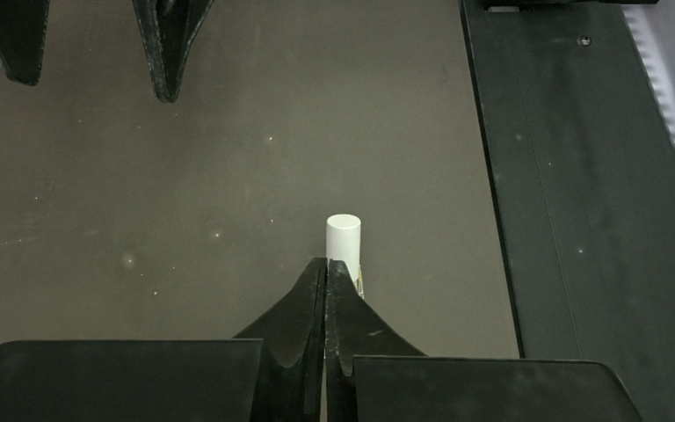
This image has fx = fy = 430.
Relative to pixel [274, 342], how far back does pixel [45, 18] sit in mm? Approx. 118 mm
How far back from the lens is pixel [591, 201] in mm? Approx. 251 mm
Pixel [168, 98] and pixel [331, 3]: which of them is farther from the lens? Pixel [331, 3]
Estimate depth: pixel [225, 306]. [mm] Approx. 229 mm
Report the depth value at pixel [444, 275]. [mm] Approx. 237 mm
How far do you reckon pixel [331, 3] is from pixel [45, 18] in mm? Approx. 188 mm
Determine the distance from pixel [168, 98] to pixel [444, 275]. [mm] Approx. 165 mm
